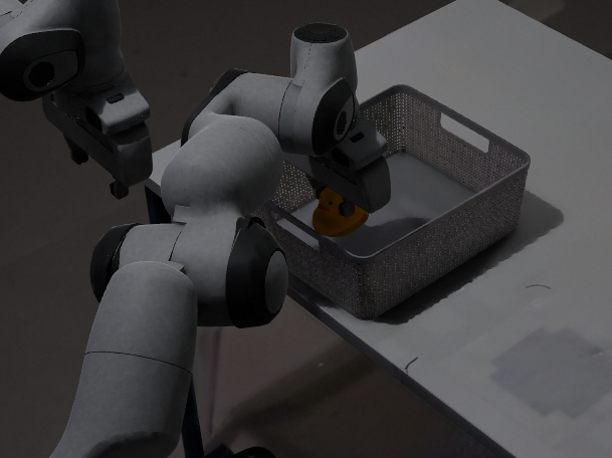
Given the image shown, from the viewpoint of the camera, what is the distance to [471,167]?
7.708 feet

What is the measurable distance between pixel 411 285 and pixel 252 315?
600 mm

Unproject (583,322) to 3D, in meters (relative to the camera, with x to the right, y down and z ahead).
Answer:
(0.383, 0.130, 2.148)

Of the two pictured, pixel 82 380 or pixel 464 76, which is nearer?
pixel 82 380

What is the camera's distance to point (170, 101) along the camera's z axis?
3.92m

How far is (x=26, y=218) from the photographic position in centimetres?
358.2

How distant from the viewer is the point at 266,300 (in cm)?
162.6

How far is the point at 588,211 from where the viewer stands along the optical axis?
91.90 inches

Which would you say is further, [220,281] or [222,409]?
[222,409]

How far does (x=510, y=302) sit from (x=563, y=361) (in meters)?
0.13

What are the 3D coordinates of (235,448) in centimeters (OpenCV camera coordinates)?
(-13.7, 42.6, 300.7)

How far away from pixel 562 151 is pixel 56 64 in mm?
978

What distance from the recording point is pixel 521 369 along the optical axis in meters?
2.08

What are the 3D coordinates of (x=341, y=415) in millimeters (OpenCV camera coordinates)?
(70, 369, 3066)

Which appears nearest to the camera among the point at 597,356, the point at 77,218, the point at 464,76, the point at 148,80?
the point at 597,356

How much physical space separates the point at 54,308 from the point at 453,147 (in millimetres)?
1275

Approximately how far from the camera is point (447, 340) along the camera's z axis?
213.0cm

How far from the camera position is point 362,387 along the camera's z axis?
312.3cm

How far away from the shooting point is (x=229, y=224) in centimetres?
165.3

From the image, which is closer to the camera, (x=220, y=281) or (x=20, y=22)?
(x=220, y=281)

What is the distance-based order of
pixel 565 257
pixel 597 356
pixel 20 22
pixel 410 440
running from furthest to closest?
pixel 410 440
pixel 565 257
pixel 597 356
pixel 20 22

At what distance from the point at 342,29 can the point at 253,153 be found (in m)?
0.36

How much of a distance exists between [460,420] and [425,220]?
0.40m
